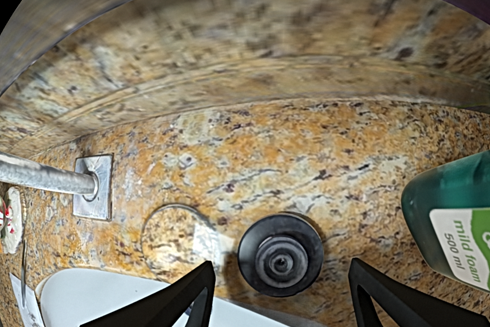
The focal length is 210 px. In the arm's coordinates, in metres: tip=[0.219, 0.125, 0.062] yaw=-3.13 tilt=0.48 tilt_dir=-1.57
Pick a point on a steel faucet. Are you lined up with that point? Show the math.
Steel faucet: pixel (96, 192)
Where the gripper would land: (281, 264)
Gap right in the image: about -0.135 m
Gap up in the image: about 0.042 m
Image right, in the arm's axes = (cos(yaw), sin(yaw)) = (cos(-3.13), sin(-3.13)) = (-1.000, -0.012)
Image up, in the arm's axes = (-sin(yaw), cos(yaw)) = (0.012, -1.000)
Move = gap right * image right + gap up * image up = -0.135 * (-1.000, -0.012) + 0.042 * (0.012, -1.000) = (0.136, -0.040) m
New position = tip + move = (0.219, 0.125) + (0.136, -0.040) = (0.355, 0.085) m
Length of the move = sqrt(0.136^2 + (-0.040)^2) = 0.142 m
Lined up (within 0.02 m)? 0.142 >= 0.02, so no
